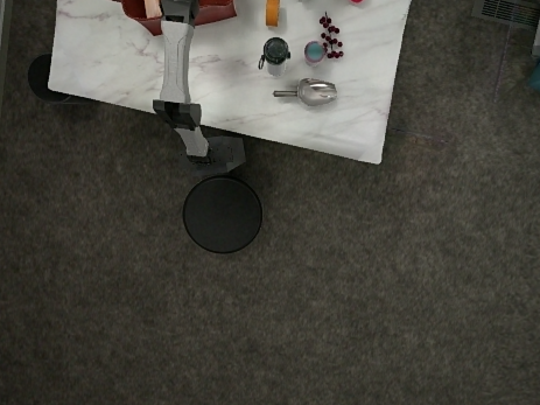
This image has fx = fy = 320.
Input: The clear container at [276, 49] and the point at [117, 286]: which one is nearer to the camera?
Output: clear container at [276, 49]
Input: distance camera the point at [430, 112]
Give it in metres. Digits only.
Output: 1.88
Input: Which is further into the scene, the point at [315, 174] or the silver metal scoop at [314, 91]?
Output: point at [315, 174]
Input: Find the distance between the point at [22, 234] and the camera. Give it in metres. Digits only.
Output: 2.09
Input: Can you tell how far the point at [82, 259] is from the camera (metres)? Digits only.
Output: 2.11
Input: Please determine how far apart the clear container at [276, 49] and the silver metal scoop at [314, 91] are. Give it in metres. Digits only.
Output: 0.27
Input: The point at [315, 174] from the point at [430, 112], distance (metres)? Digits only.
Output: 0.78
